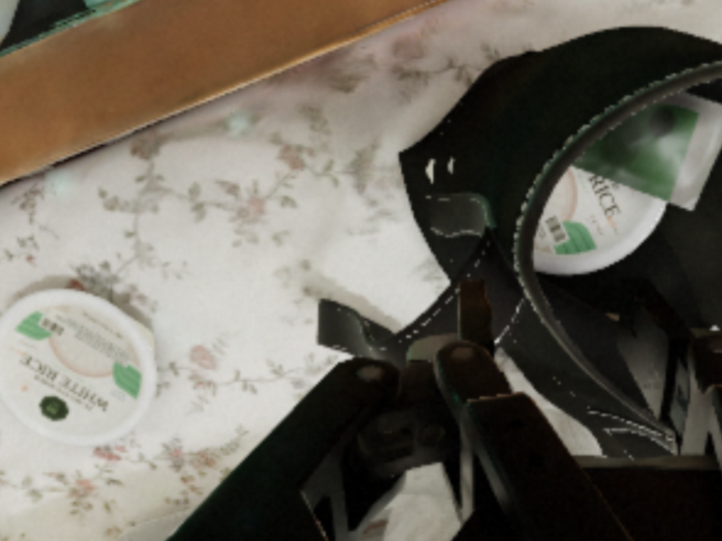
the white rice bowl near (67, 363) depth: 0.554 m.
the point at (373, 272) depth: 0.522 m.
the point at (549, 246) depth: 0.405 m.
the point at (370, 138) depth: 0.492 m.
